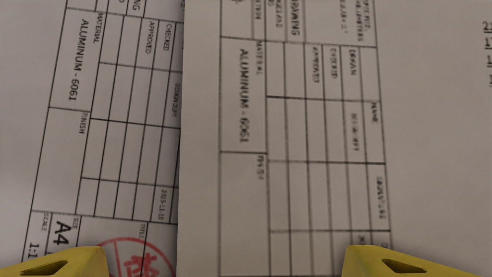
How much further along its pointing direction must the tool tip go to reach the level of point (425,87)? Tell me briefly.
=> About 0.034 m, forward only.
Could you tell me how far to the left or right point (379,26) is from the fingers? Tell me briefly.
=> Best guess: 0.038 m to the right.
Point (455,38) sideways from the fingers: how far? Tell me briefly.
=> 0.058 m to the right.
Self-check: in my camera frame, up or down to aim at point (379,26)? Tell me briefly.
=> It has to go up to point at point (379,26).
